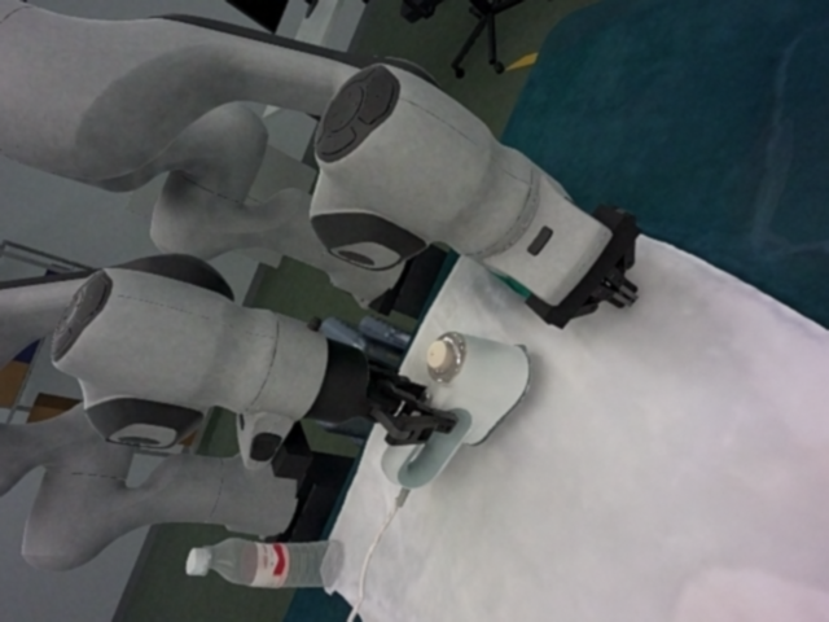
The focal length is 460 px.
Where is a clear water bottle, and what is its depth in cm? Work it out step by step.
Location: (251, 565)
Edges: (203, 561), (341, 565)
Size in the image = √((341 − 203)² + (565 − 561)²) = 138 px
Physical size ≈ 19.4 cm
Distance from the camera = focal length × physical size / size in the image = 460 × 19.4 / 138 = 64.7 cm
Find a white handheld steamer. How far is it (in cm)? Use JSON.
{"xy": [482, 395], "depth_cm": 48.5}
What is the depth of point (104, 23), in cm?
32.5
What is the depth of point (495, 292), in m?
0.635
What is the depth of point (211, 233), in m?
0.685
